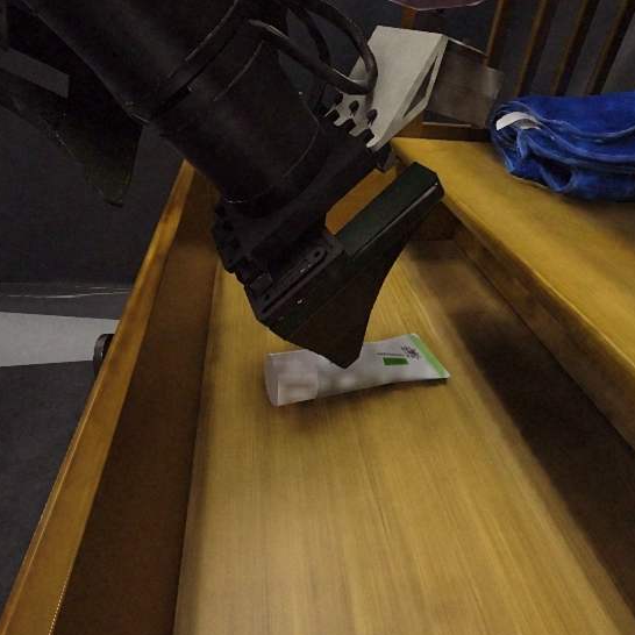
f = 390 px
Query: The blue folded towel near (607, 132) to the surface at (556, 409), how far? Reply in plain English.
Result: It comes to 24.7 centimetres.
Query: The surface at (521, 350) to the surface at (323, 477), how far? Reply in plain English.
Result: It comes to 23.0 centimetres.
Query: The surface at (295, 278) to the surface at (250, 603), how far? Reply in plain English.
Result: It comes to 16.4 centimetres.
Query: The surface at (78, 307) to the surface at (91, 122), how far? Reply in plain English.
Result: It comes to 108.1 centimetres.
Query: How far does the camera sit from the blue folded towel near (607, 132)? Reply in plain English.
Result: Close to 31.8 centimetres.
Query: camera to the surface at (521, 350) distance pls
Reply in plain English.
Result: Looks like 35.3 centimetres.
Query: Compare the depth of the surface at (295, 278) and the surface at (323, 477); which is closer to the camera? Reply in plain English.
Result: The surface at (295, 278) is closest.
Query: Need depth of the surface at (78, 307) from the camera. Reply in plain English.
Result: 126.3 centimetres from the camera.
